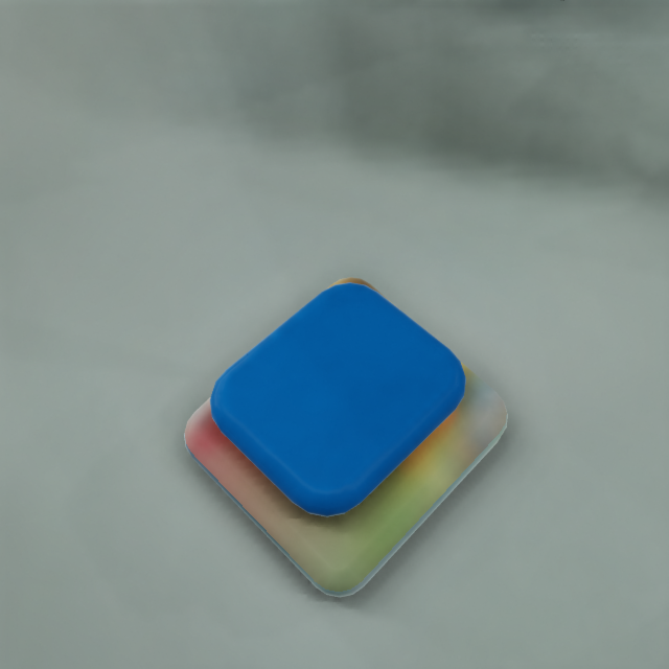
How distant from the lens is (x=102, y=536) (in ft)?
1.194

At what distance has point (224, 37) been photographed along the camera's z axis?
1.556 feet

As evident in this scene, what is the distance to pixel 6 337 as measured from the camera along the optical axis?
40.5 cm

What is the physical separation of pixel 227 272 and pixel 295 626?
0.597ft

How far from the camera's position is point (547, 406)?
379mm

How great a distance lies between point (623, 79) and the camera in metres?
0.450

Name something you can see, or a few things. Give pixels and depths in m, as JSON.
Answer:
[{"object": "blue rounded block", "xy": [319, 401], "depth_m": 0.332}]

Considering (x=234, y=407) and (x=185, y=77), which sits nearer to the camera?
(x=234, y=407)

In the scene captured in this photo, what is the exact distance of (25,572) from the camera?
0.359 metres

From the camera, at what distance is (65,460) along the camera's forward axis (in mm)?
379

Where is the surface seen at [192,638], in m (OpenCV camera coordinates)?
(-0.063, 0.136, 0.346)

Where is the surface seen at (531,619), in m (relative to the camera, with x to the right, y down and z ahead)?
(0.087, 0.126, 0.343)

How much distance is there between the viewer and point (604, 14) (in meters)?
0.468

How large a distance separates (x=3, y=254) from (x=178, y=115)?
127 mm

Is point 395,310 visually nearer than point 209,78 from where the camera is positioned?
Yes

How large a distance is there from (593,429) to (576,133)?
0.172 metres

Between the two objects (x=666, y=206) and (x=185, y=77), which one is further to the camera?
(x=185, y=77)

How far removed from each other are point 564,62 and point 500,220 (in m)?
0.115
